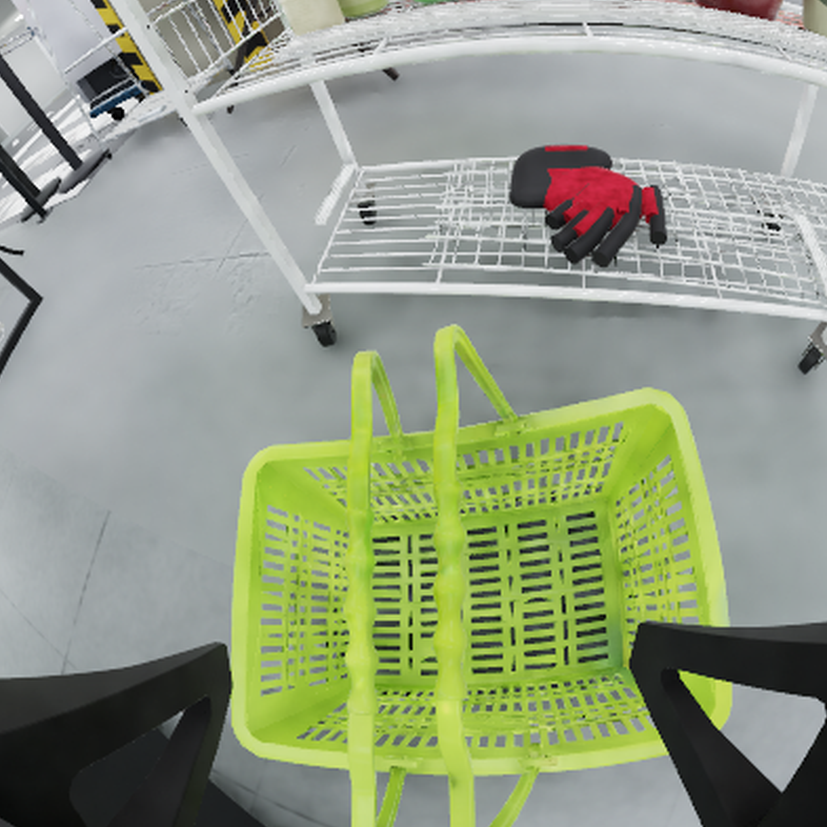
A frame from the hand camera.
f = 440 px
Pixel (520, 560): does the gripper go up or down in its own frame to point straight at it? down
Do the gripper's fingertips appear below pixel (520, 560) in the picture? yes
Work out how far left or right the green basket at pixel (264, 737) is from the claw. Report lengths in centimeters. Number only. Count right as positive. -9.9
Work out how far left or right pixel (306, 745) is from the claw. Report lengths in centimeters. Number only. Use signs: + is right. -6.5
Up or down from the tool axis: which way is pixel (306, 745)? down
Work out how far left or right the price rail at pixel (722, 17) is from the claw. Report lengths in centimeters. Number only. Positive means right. +25.7
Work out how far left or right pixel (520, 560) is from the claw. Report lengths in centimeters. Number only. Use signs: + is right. +13.1
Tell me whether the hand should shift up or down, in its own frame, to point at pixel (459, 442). up
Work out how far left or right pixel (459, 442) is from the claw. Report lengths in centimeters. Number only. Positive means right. +4.3
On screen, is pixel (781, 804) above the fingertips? no
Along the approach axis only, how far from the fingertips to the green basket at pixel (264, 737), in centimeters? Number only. 15.9
